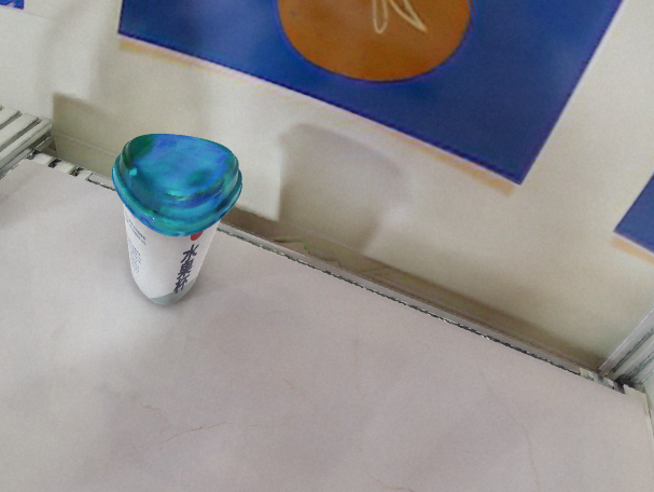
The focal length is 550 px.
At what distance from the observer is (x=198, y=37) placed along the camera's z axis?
0.483 metres

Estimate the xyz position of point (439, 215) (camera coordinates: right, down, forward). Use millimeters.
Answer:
(110, -31, 536)

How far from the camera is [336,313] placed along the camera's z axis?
0.487m

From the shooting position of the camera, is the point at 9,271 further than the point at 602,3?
Yes

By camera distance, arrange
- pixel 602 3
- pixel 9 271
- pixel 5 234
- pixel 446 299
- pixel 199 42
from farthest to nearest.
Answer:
1. pixel 446 299
2. pixel 199 42
3. pixel 5 234
4. pixel 9 271
5. pixel 602 3

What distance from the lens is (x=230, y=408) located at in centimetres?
38.1

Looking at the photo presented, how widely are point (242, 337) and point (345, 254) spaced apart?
0.189 meters

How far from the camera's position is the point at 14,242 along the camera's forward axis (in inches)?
17.06

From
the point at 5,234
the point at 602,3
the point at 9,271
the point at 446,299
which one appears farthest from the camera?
the point at 446,299

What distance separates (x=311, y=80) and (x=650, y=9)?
30.2cm

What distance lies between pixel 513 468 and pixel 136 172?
371 millimetres

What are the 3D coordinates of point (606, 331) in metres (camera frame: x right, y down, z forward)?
(0.317, 0.092, 0.565)

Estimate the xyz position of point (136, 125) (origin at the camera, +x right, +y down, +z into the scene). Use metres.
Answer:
(-0.201, -0.130, 0.554)

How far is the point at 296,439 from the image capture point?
37.8 centimetres

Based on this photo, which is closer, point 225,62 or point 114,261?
point 114,261

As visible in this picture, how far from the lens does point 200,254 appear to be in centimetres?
41.9

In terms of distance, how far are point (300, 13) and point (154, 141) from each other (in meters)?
0.173

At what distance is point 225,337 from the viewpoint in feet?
1.409

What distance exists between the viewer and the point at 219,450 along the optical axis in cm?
35.3

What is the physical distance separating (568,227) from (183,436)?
1.307ft

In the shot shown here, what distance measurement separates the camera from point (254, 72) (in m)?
0.494

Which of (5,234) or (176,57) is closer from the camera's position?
(5,234)

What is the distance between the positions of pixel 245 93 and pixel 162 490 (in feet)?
1.167
